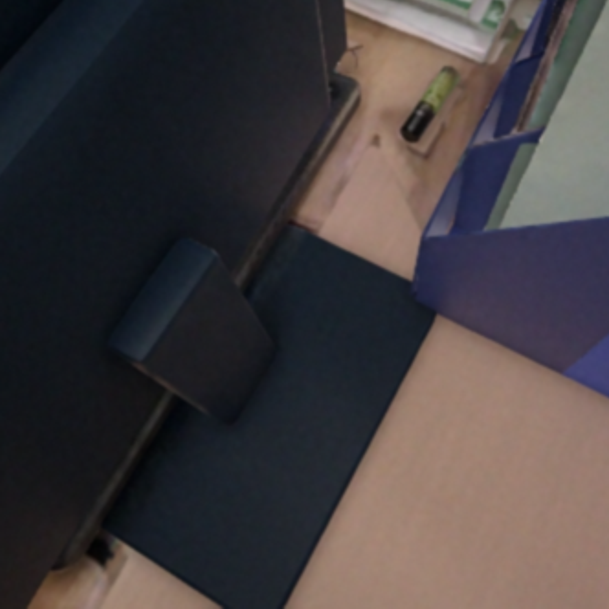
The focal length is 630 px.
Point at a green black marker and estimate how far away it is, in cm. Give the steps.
Position in the image: (409, 134)
Endpoints: (405, 139), (442, 86)
Size in pixels = √((442 - 405)² + (139 - 86)²) = 65 px
True size ≈ 6.1 cm
Distance = focal length · true size / size in pixels = 630 · 6.1 / 65 = 59.1 cm
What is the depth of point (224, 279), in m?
0.34
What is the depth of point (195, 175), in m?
0.32
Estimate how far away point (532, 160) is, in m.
0.39
